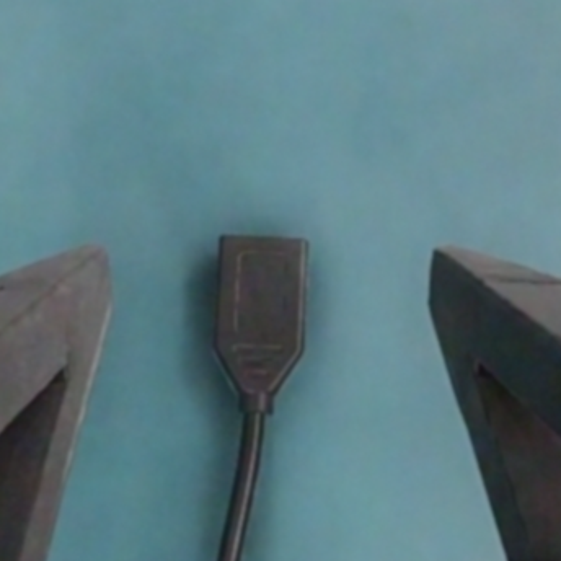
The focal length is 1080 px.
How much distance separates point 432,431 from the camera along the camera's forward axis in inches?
8.01

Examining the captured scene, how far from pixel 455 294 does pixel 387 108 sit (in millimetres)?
77

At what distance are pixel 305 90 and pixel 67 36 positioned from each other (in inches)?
1.94

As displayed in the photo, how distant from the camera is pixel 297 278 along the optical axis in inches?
7.90

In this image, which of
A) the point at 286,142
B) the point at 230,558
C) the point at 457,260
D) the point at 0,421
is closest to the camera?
the point at 0,421

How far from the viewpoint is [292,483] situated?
0.20 metres

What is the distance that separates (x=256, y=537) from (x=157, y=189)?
0.07 metres

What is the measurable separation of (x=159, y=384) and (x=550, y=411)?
0.10 metres

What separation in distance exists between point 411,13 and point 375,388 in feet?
0.26

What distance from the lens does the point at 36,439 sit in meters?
0.14

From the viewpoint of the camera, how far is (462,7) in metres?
0.23

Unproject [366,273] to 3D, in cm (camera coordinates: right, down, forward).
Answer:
(1.7, -0.1, 21.1)

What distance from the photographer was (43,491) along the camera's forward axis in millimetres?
135

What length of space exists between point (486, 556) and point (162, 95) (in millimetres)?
110

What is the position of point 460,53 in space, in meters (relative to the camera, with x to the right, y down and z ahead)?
(0.037, -0.047, 0.224)

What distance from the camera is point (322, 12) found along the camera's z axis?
0.23 m

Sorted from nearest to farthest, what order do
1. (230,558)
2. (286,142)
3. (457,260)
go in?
(457,260)
(230,558)
(286,142)

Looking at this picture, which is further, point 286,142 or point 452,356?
point 286,142

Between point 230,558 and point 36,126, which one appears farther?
point 36,126

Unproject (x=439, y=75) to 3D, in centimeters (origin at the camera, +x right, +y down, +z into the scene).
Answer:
(3.2, -4.2, 22.2)

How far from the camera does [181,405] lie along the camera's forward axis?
0.20 m

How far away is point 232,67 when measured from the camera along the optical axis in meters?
0.22
